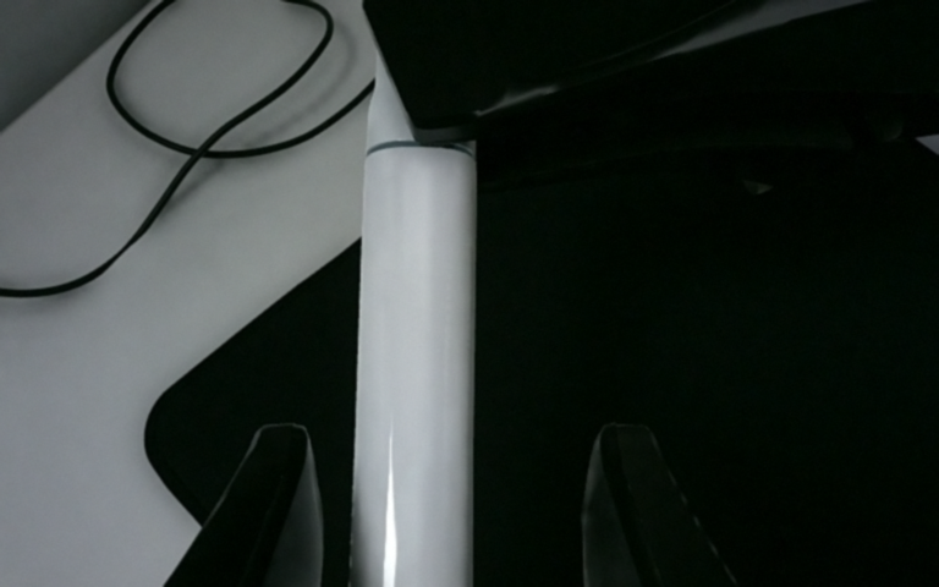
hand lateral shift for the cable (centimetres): 12.3 to the left
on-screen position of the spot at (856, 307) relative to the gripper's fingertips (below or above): above
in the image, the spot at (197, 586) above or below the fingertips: below
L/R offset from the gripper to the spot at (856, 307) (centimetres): 13.2 to the right
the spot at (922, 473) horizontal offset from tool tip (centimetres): 14.0 to the right
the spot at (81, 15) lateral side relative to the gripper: left
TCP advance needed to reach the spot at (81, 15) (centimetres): 25.4
